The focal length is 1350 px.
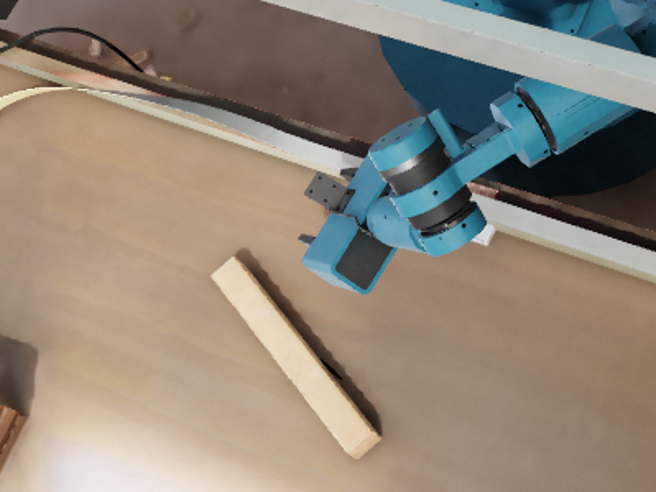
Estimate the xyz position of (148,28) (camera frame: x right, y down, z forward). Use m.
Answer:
(-0.349, -0.423, 2.661)

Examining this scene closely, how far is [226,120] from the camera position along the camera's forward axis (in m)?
1.517

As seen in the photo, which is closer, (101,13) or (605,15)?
(605,15)

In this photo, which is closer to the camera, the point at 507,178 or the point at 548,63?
the point at 548,63

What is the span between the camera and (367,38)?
2497 millimetres

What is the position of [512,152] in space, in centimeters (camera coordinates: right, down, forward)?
(14.8, -7.5, 107.9)

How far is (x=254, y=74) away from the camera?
8.363 feet

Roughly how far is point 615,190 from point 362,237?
3.648ft

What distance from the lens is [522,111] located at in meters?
1.068

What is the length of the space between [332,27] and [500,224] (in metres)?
1.217

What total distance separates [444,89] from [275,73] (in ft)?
1.772

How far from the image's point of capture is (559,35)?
0.946 m

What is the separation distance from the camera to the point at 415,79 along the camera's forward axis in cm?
210.1

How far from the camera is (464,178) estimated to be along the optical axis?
3.533 feet

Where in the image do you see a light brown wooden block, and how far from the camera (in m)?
[303,372], 1.395 m

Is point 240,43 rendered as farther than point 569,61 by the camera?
Yes

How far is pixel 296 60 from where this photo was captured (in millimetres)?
2530

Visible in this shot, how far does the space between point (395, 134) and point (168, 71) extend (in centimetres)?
158.5
